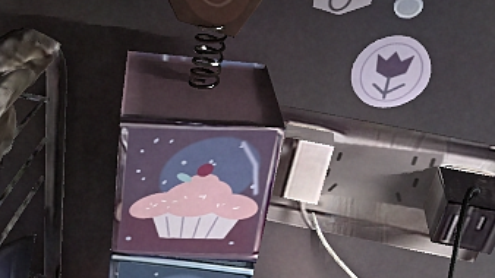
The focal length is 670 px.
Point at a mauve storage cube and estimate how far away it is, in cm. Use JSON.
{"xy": [230, 111], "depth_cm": 37.1}
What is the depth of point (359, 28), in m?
0.447
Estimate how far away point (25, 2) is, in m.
0.487
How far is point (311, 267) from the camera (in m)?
0.559
